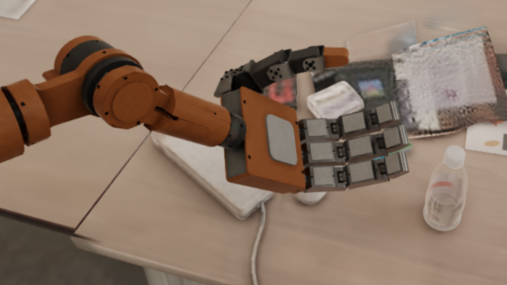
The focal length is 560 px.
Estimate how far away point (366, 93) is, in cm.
111.9
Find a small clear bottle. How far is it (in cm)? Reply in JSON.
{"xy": [439, 192], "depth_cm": 84.1}
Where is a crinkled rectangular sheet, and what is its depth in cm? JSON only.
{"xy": [437, 68], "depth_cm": 114.2}
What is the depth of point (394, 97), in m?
1.11
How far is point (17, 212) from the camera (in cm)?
95.6
